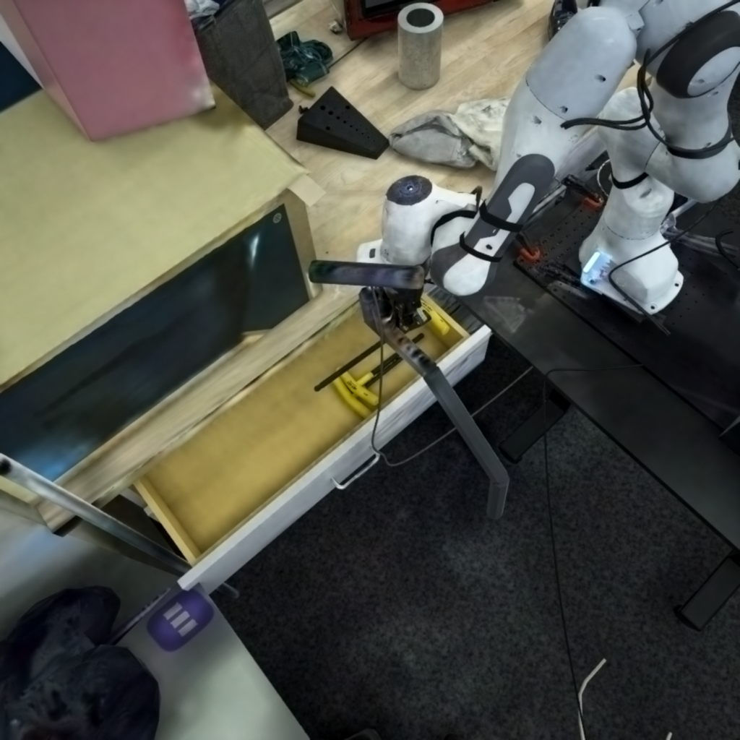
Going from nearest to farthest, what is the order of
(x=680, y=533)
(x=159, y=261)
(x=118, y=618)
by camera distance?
1. (x=159, y=261)
2. (x=118, y=618)
3. (x=680, y=533)

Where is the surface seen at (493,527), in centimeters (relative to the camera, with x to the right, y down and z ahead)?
(37.4, 47.9, 193.4)

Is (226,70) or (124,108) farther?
(226,70)

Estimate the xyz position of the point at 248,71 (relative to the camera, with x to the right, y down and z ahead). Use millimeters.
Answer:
(-257, -634, 1355)

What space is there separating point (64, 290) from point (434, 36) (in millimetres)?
977

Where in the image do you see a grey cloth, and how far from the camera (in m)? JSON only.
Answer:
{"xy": [427, 143], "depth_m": 1.409}

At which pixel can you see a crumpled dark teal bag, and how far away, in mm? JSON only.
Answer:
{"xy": [314, 71], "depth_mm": 1543}

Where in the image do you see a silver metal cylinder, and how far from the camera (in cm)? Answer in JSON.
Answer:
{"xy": [416, 32], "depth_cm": 139.2}

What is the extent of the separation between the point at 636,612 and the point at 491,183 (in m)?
1.27

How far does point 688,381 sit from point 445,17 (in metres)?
1.09

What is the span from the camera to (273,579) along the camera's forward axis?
6.272 ft

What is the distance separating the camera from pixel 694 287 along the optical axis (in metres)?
1.37

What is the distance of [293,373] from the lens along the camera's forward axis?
4.617 feet

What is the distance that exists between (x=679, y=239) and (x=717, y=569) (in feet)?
3.08

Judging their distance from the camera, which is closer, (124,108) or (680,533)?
(124,108)

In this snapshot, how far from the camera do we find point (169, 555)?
1400 millimetres

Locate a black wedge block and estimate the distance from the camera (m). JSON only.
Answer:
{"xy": [342, 118], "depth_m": 1.455}

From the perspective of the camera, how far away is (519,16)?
1621mm

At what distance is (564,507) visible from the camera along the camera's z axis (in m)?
1.95

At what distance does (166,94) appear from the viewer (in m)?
1.02

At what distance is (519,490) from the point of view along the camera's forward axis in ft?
6.49
